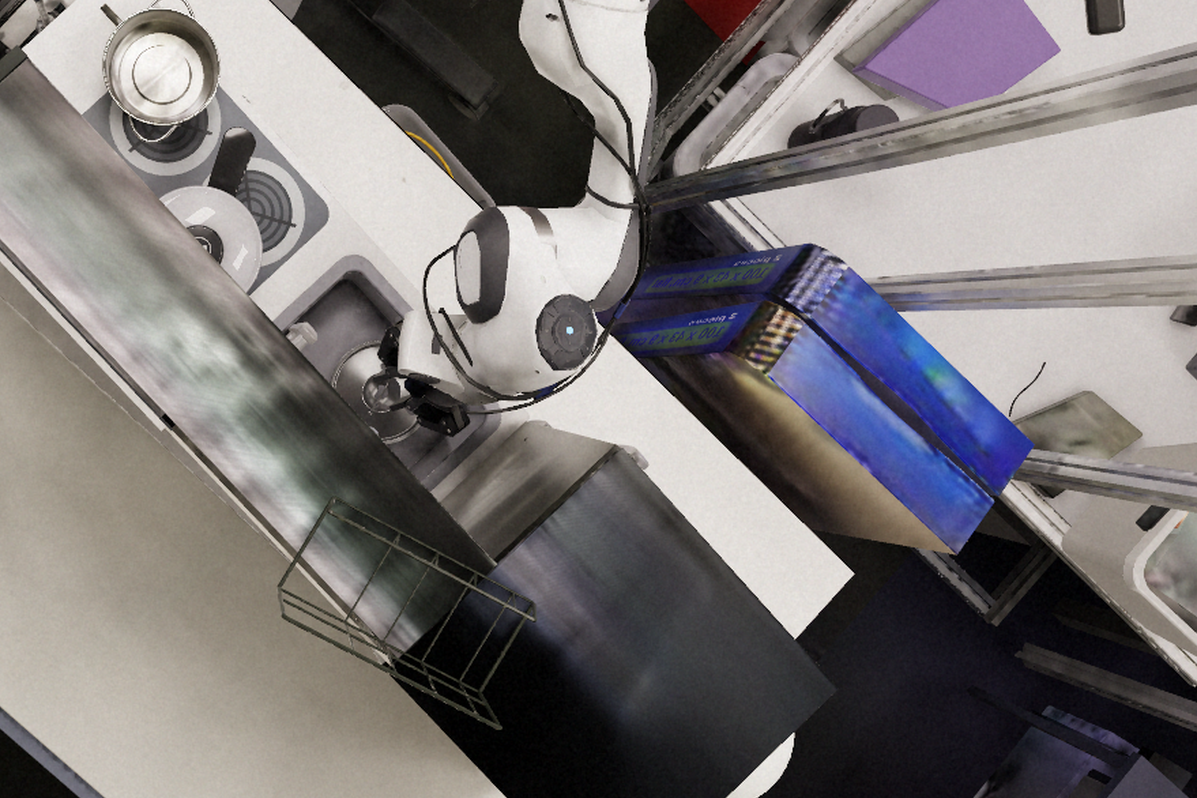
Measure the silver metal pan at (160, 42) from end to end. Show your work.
Physical size: about 12.5 cm
Edge pixels: (129, 16), (193, 116)
Size in the image = sqrt((193 - 129)^2 + (116 - 16)^2) = 119 px
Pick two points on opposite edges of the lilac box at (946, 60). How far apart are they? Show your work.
Physical size: about 23.2 cm
Edge pixels: (900, 96), (1024, 1)
Size in the image = sqrt((1024 - 900)^2 + (96 - 1)^2) = 156 px
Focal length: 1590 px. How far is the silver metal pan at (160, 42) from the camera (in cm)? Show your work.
Distance from the camera = focal length * physical size / size in the image = 1590 * 12.5 / 119 = 167.0 cm
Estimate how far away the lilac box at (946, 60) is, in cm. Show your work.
Distance from the camera = focal length * physical size / size in the image = 1590 * 23.2 / 156 = 236.5 cm
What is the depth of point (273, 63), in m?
2.226
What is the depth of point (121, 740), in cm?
177.4
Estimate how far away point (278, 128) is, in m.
2.232
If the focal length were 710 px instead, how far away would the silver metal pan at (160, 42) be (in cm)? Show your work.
Distance from the camera = focal length * physical size / size in the image = 710 * 12.5 / 119 = 74.6 cm
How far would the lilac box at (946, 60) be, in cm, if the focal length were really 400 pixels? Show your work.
Distance from the camera = focal length * physical size / size in the image = 400 * 23.2 / 156 = 59.5 cm
